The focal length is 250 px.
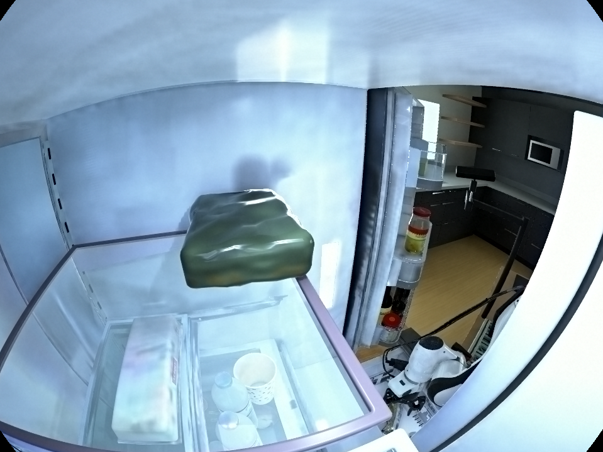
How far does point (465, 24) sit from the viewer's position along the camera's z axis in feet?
0.28

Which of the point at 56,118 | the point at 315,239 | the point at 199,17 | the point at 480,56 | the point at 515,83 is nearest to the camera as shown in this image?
the point at 199,17

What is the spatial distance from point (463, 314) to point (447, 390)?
0.30 metres

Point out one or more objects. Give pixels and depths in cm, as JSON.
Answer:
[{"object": "pickle jar", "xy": [417, 229], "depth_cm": 77.4}]

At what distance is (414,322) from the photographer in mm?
1986

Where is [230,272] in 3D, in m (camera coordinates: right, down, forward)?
(-0.078, 0.051, 0.264)

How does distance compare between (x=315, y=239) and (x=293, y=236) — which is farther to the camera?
(x=315, y=239)

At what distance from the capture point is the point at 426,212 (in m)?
0.76

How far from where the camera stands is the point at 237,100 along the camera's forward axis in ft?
1.27

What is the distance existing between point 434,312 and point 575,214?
2.35 meters

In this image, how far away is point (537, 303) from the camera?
17.0 cm

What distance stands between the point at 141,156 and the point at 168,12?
351 mm

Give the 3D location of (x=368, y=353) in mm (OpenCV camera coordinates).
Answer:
(518, 991, 1730)

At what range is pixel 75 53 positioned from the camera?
0.289 ft

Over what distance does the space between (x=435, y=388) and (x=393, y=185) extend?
523mm

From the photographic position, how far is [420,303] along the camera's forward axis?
2.20m

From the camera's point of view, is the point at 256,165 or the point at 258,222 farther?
the point at 256,165

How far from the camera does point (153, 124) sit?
1.154 ft
